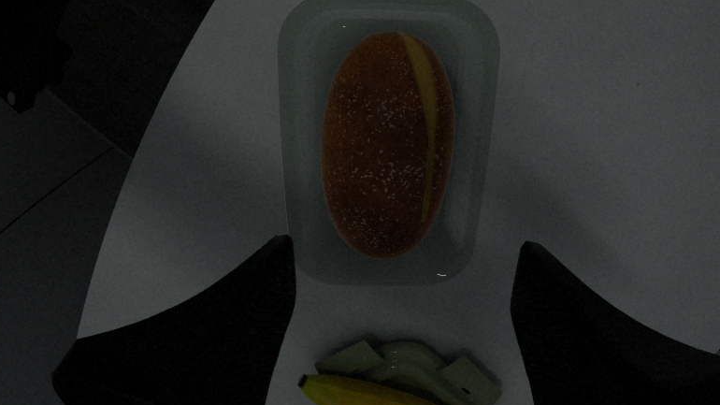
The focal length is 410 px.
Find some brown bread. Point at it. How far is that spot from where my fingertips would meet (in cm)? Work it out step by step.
Where the fingertips would meet: pixel (406, 267), depth ≈ 11.5 cm
Brown bread: pixel (366, 152), depth ≈ 17.2 cm
Forward = object depth − fingertip depth = 17.2 − 11.5 = 5.7 cm
Right of the fingertips ≈ -1.5 cm
Down from the fingertips ≈ -3.5 cm
Distance = √(forward² + right² + down²) = √(5.7² + (-1.5)² + (-3.5)²) = 6.9 cm
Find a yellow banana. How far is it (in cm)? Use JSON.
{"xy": [337, 392], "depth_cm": 25.1}
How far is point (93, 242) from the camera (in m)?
0.669
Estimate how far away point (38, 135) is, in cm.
73.1
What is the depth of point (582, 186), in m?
0.245
